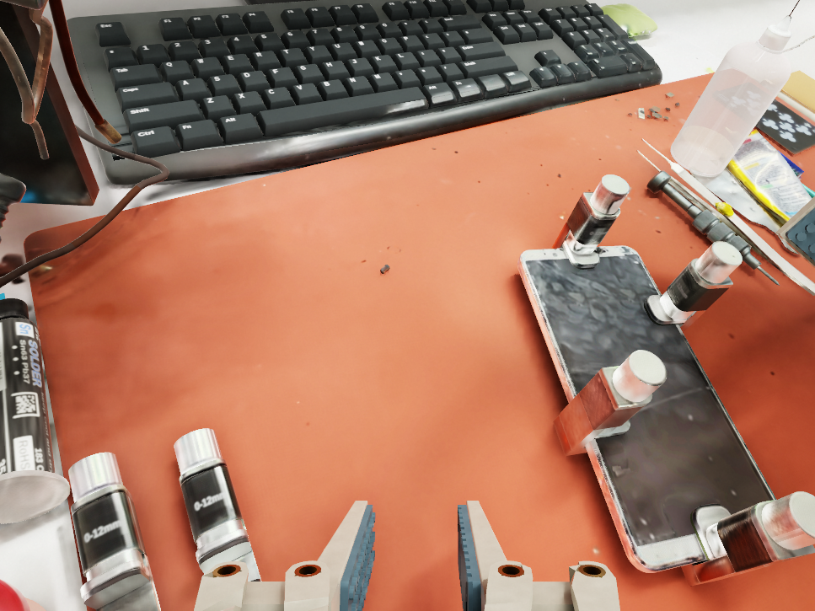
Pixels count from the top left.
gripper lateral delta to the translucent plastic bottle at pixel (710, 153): 0.207 metres right
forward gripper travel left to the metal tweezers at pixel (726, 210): 0.163 metres
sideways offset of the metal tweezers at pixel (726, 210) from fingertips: 0.203 metres right
